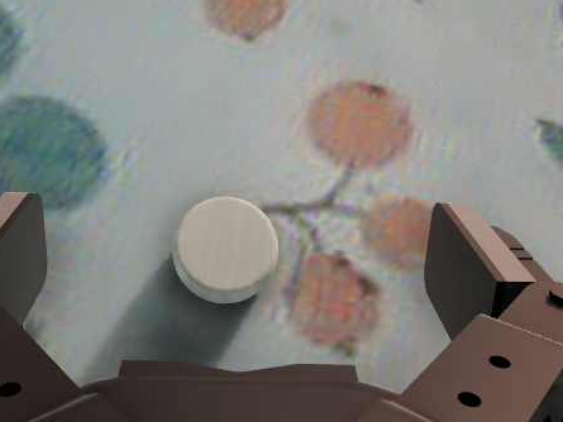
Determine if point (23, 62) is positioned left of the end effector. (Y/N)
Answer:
Y
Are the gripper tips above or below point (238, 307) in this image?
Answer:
The gripper tips appear above point (238, 307) in the image.
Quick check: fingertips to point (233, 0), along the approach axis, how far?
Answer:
Close to 2 inches.
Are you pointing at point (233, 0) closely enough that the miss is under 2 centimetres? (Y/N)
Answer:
N
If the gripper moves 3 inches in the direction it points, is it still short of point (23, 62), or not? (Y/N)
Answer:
N
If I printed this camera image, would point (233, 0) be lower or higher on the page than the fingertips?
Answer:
In the camera image, point (233, 0) appears higher than the fingertips.
